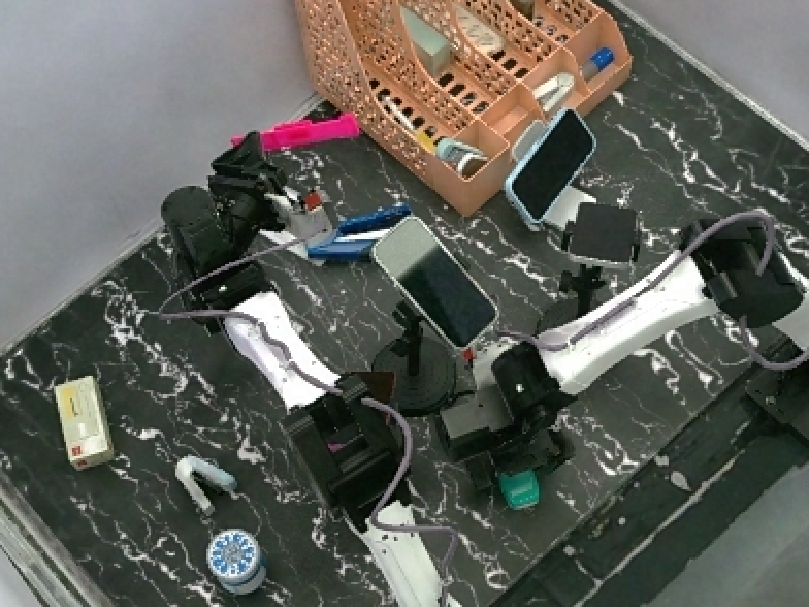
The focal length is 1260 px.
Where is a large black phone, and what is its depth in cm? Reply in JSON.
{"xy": [417, 277], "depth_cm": 136.3}
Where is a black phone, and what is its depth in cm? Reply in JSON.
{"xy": [543, 174], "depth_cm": 164.3}
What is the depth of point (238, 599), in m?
1.568
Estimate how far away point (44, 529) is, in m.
1.653
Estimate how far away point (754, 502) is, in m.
1.546
